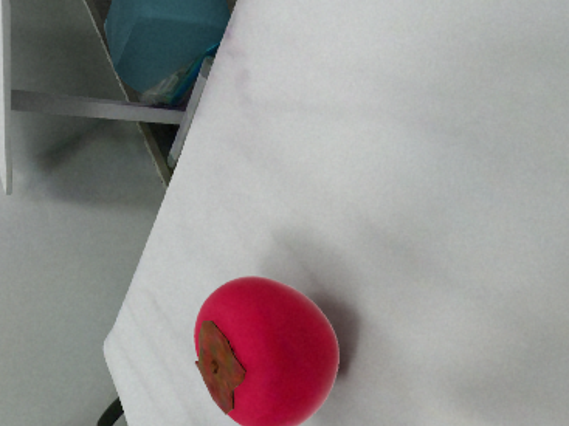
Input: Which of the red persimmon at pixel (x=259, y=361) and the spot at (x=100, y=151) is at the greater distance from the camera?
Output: spot at (x=100, y=151)
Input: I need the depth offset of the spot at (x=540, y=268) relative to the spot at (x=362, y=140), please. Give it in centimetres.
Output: -5.1
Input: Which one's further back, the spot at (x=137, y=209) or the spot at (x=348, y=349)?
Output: spot at (x=137, y=209)
